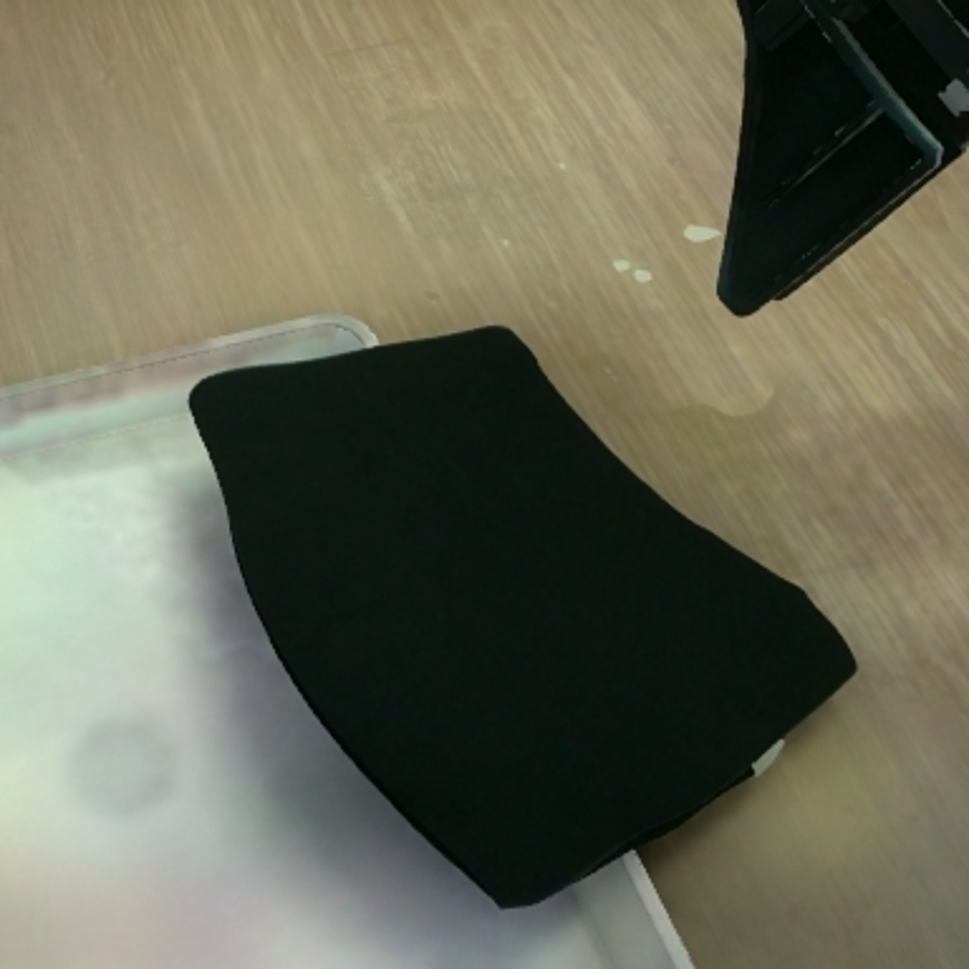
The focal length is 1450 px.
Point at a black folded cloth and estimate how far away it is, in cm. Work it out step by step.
Pixel: (440, 579)
Opposite edges: (262, 363), (706, 807)
Size in the image = √((706 - 262)² + (807 - 363)²) = 628 px
True size ≈ 21.9 cm
Distance = focal length · true size / size in the image = 1450 · 21.9 / 628 = 50.6 cm
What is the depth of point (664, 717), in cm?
47.0
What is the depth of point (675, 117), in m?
0.708
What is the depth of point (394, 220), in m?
0.651
